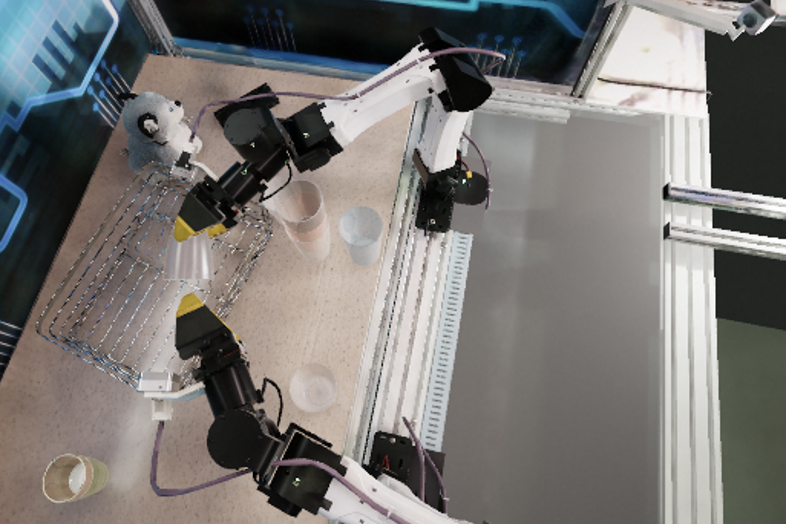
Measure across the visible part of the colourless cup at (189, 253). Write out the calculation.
Physical span ≈ 6.5 cm
Edges: (165, 253), (211, 253)
Span in the image = 211 - 165 = 46 px
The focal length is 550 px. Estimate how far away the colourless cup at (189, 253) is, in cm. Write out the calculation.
Depth = focal length · physical span / span in the image = 550 · 6.5 / 46 = 77.7 cm
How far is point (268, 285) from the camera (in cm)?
114.4
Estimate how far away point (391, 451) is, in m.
0.98
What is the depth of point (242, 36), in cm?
139.4
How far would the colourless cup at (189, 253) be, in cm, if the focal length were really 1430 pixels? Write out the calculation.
Depth = focal length · physical span / span in the image = 1430 · 6.5 / 46 = 202.1 cm
